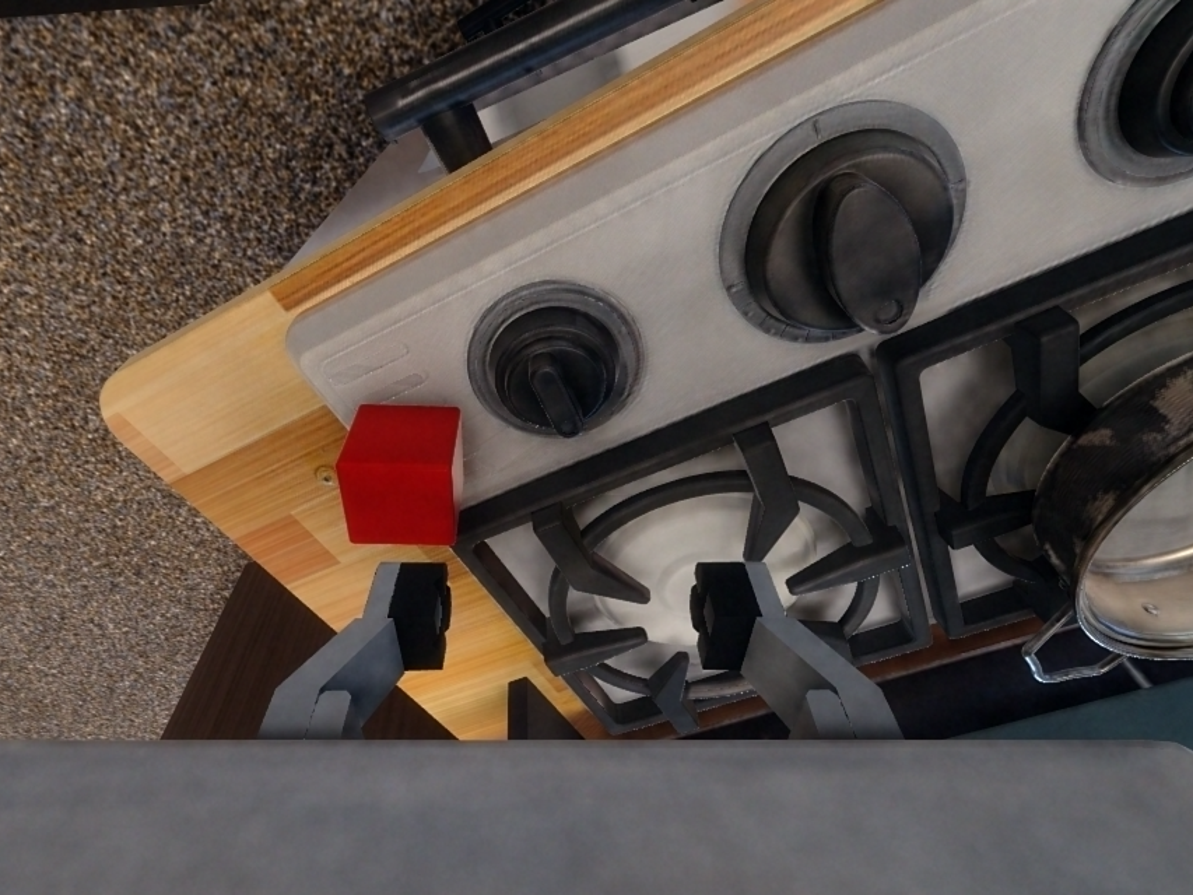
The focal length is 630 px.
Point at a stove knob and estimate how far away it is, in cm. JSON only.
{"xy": [888, 220], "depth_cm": 13.5}
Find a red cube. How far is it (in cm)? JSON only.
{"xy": [396, 477], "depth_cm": 16.2}
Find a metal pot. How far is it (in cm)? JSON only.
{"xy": [1108, 527], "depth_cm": 15.1}
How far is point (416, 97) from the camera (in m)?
0.187
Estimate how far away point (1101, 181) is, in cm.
15.2
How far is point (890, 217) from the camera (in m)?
0.134
